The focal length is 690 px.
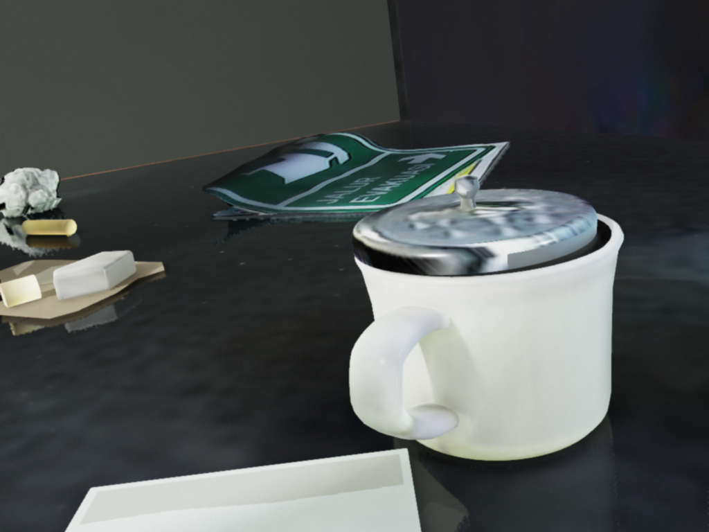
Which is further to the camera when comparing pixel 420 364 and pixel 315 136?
pixel 315 136

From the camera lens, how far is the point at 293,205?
1.958 ft

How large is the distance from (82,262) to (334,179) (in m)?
0.300

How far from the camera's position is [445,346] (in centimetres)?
19.3

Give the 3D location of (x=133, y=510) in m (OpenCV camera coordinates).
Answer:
(-0.064, 0.071, 0.200)

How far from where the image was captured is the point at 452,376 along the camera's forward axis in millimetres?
196

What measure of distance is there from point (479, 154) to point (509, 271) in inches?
22.21

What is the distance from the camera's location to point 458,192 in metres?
0.212

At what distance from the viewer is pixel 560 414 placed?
0.198 meters

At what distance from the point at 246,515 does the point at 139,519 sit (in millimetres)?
31

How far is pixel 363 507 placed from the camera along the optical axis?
18.7cm

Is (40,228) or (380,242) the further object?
(40,228)

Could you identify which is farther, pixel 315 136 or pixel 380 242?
pixel 315 136

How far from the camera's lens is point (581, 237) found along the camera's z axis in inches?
7.53

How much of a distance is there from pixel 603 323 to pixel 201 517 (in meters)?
0.127

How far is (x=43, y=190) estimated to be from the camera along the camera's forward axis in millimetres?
776

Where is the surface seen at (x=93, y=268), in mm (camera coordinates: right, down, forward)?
(-159, 1, 422)
